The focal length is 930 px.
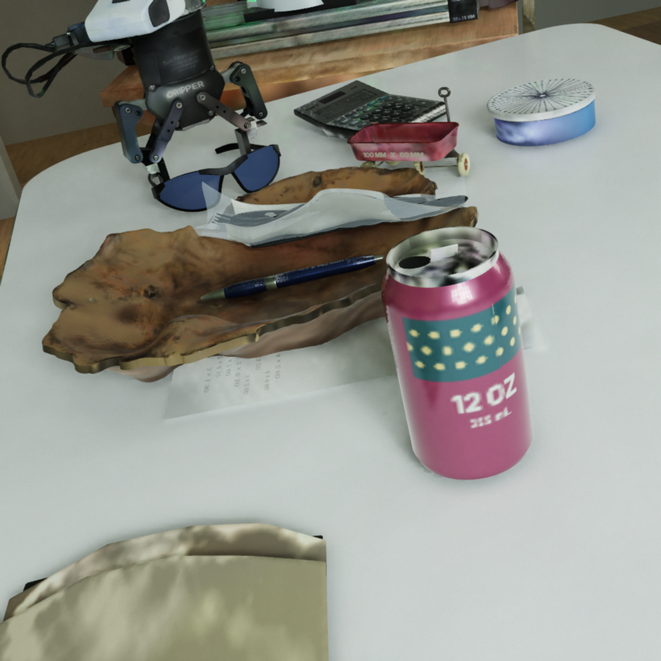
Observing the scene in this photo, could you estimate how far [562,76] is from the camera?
3.425 feet

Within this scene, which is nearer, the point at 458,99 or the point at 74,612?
the point at 74,612

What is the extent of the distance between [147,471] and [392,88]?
0.725 meters

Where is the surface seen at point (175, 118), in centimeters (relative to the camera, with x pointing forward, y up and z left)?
(92.3, 21.1, 15.4)

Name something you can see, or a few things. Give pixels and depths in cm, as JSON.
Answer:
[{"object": "long grey plastic packaging", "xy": [234, 228], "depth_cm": 72.3}, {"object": "blue pen", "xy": [272, 284], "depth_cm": 69.6}, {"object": "red toy wagon", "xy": [420, 136], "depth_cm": 87.9}, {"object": "pink soda can", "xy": [449, 327], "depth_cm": 43.5}]

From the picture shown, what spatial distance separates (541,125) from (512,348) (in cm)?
46.9

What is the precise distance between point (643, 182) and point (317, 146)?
377 millimetres

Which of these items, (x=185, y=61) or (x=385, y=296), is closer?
(x=385, y=296)

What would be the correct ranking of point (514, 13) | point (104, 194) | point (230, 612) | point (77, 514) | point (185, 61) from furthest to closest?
point (514, 13)
point (104, 194)
point (185, 61)
point (77, 514)
point (230, 612)

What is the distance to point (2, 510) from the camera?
0.553 meters

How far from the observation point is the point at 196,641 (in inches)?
16.36

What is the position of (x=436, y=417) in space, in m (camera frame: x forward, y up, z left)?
(0.466, -0.044, -0.053)

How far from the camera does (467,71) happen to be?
3.737ft

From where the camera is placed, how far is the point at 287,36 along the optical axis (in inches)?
53.34

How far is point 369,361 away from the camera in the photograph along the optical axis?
608 mm

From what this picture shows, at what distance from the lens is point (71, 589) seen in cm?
45.4

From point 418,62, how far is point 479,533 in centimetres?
88.8

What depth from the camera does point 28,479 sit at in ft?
1.886
